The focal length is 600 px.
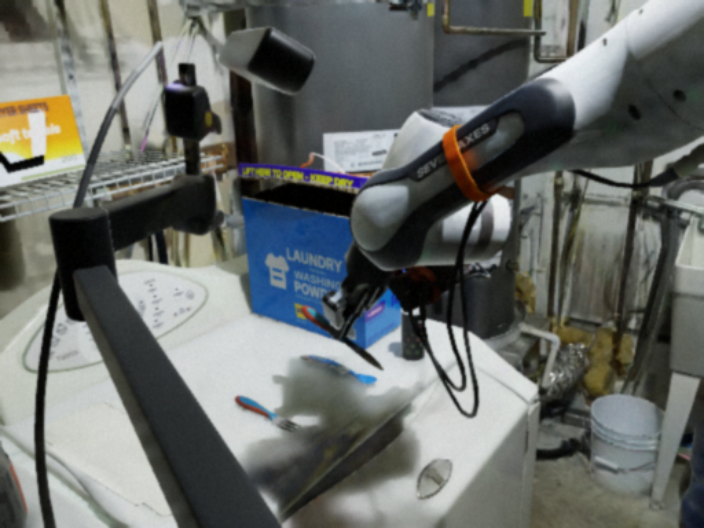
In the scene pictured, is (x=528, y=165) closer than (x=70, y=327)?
Yes

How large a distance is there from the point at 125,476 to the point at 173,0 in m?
1.148

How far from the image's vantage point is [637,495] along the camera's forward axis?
1987 millimetres

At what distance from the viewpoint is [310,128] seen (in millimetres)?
1406

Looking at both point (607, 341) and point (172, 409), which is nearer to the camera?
point (172, 409)

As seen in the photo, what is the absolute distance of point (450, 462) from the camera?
34.17 inches

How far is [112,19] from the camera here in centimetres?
132.7

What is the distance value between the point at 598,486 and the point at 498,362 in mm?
1255

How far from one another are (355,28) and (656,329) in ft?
5.103

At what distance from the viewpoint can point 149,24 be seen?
140.7cm

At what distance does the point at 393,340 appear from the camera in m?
1.110

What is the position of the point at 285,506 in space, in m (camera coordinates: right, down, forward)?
(-0.081, 0.296, 0.733)

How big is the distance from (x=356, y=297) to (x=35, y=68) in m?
0.874

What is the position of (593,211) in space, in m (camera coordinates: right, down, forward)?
(0.873, -0.192, 2.177)

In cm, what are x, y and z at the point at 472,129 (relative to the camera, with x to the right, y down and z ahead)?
(10.1, -11.2, 50.3)

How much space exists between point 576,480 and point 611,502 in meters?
0.133

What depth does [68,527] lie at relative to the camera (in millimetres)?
692

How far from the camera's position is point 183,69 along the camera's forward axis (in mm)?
421

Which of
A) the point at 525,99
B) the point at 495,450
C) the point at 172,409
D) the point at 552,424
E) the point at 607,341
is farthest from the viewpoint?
the point at 552,424

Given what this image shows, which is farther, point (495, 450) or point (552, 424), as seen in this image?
point (552, 424)

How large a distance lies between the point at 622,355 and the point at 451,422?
1.542m

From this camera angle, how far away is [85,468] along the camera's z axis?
0.781 meters

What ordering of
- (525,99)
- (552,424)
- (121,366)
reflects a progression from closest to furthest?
1. (121,366)
2. (525,99)
3. (552,424)
